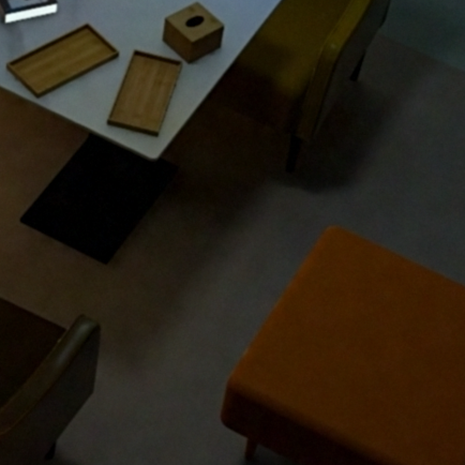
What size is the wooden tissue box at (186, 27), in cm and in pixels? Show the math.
Real size ≈ 15.2 cm
Edge pixels: (172, 14), (213, 51)
Apparent size = √((213 - 172)² + (51 - 14)²) = 55 px
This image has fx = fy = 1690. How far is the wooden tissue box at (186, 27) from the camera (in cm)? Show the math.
Distance = focal length · real size / apparent size = 1690 · 15.2 / 55 = 467.1 cm
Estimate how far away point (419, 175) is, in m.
5.390
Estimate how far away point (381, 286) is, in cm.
448.5
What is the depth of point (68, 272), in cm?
494.7
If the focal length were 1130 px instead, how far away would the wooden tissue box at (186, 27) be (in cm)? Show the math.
Distance = focal length · real size / apparent size = 1130 · 15.2 / 55 = 312.3 cm
